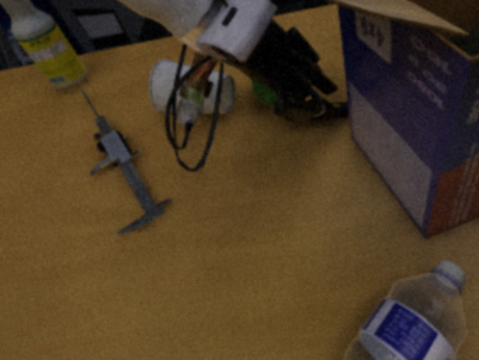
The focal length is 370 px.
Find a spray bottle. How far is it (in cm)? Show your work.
Location: (62, 66)
Edges: (24, 49), (56, 23)
Apparent span = sqrt((56 - 24)**2 + (49 - 23)**2) = 41 px
Real span ~ 6.8 cm
Depth = focal length * real span / apparent span = 370 * 6.8 / 41 = 61.4 cm
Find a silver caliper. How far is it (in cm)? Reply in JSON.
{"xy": [110, 146], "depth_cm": 54.8}
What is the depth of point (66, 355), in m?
0.363
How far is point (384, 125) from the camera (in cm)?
37.6
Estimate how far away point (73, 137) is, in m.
0.603
